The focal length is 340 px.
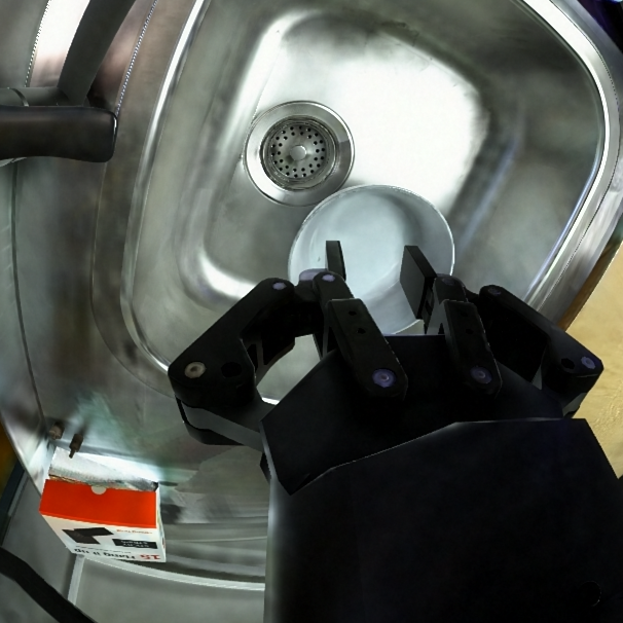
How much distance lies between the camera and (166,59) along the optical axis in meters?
0.153

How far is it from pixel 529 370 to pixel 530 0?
0.262 metres

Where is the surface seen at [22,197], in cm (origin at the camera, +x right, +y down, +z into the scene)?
(-22.6, -8.7, 18.5)

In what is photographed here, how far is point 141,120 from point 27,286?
18.3 cm

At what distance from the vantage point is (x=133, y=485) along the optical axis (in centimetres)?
37.7

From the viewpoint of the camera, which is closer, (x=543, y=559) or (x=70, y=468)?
(x=543, y=559)

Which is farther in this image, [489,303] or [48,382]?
[48,382]

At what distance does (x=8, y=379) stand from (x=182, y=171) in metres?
0.270

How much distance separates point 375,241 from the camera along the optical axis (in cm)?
38.8

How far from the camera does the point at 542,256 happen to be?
268mm

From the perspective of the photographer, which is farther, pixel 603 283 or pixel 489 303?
pixel 603 283

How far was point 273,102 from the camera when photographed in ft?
0.984

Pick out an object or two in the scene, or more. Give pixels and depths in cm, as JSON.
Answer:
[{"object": "sink strainer", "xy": [312, 154], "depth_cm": 36.0}, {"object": "grey faucet", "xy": [109, 16], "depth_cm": 9.4}, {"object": "tap lever", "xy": [68, 130], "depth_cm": 8.0}]

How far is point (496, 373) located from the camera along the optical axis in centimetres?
7.6

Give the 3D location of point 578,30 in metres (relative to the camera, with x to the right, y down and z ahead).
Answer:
(0.213, -0.223, 0.139)

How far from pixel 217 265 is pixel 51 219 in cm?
21.2

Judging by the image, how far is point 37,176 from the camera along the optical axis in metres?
0.179

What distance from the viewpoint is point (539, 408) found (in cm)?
7.3
